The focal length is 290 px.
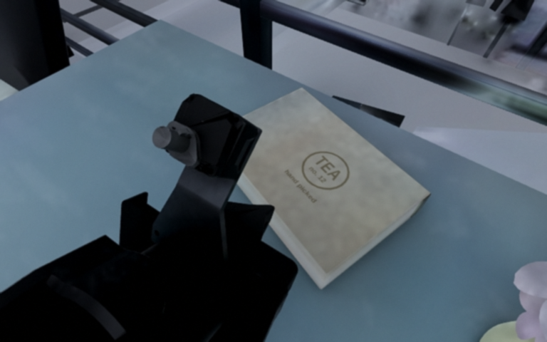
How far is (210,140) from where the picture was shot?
0.105 meters

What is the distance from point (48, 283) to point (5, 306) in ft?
0.043

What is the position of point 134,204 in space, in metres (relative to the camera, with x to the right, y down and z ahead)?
(-0.075, 0.018, 0.157)

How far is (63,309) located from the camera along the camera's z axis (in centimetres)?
11.3

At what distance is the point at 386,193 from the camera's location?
316 millimetres

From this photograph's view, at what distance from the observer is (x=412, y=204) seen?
1.009ft

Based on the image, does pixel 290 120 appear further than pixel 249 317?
Yes

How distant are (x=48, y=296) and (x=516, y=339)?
311 mm

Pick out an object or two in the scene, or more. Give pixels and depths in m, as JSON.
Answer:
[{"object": "beige box", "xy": [349, 206], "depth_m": 0.306}]

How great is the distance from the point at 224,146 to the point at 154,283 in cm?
6.3

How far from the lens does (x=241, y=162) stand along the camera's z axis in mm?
123

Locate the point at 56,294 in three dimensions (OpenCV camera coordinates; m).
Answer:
(-0.084, 0.048, 0.112)

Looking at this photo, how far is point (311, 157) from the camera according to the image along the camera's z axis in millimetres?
345

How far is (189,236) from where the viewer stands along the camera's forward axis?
138 mm

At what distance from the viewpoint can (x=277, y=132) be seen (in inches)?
14.47

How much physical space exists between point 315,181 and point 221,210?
0.211 m

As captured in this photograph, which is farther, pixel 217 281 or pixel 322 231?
pixel 322 231

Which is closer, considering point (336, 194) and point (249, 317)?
point (249, 317)
